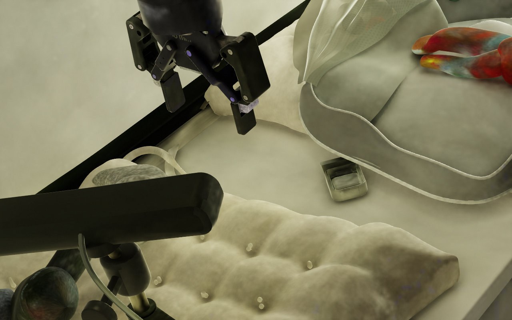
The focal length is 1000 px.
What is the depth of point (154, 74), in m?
0.978
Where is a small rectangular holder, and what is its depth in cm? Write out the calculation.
Location: (338, 176)
Opposite edges: (326, 183), (361, 171)
Apparent span = sqrt((361 - 326)^2 + (183 - 171)^2) = 37 px
Physical span ≈ 4.0 cm
Depth = focal length * physical span / apparent span = 1000 * 4.0 / 37 = 108.1 cm
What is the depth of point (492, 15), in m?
1.213
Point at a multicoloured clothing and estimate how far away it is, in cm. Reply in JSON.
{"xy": [486, 58], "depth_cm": 104.9}
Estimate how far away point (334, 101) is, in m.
1.117
